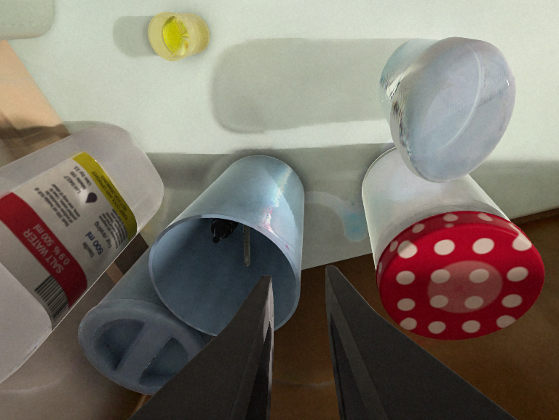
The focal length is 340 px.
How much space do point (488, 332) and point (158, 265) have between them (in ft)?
0.614

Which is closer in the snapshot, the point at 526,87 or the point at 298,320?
the point at 526,87

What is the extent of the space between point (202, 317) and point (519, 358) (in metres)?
0.206

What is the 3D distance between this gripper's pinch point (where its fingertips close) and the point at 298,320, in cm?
22.4

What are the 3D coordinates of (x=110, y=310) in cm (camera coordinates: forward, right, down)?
(21.6, -10.7, 6.4)

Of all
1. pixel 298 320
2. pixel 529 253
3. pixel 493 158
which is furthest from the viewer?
pixel 298 320

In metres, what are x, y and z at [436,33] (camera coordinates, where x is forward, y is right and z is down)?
(0.219, 0.101, -0.114)

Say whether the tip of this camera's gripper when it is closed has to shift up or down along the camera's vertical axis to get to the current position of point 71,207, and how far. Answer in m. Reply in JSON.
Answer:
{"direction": "up", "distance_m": 0.027}

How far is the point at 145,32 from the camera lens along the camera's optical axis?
0.240 m

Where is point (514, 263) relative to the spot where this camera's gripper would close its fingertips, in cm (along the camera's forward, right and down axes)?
(4.4, 10.4, 0.0)

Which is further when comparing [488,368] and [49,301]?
[488,368]

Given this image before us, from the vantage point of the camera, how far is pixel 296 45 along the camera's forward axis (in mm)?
233

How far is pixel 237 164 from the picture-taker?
258 mm

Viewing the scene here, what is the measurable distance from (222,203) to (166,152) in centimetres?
12.7

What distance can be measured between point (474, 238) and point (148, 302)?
18.9 cm

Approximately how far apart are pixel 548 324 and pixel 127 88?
1.136 ft

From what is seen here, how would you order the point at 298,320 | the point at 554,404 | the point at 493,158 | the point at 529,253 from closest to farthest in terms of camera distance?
the point at 529,253 → the point at 554,404 → the point at 493,158 → the point at 298,320

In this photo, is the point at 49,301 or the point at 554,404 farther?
the point at 554,404

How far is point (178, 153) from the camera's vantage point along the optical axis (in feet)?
0.930

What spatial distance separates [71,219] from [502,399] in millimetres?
274

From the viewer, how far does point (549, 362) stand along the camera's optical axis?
8.25 inches

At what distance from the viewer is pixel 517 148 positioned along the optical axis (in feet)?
0.815

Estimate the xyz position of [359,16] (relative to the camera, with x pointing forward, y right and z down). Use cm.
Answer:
(22.0, 5.2, -12.5)

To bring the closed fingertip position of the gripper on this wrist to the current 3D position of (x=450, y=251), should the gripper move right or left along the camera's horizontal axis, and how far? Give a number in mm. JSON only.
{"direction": "right", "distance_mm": 74}

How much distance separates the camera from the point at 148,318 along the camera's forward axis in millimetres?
215

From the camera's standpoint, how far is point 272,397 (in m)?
0.264

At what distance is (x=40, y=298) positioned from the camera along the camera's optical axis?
0.164m
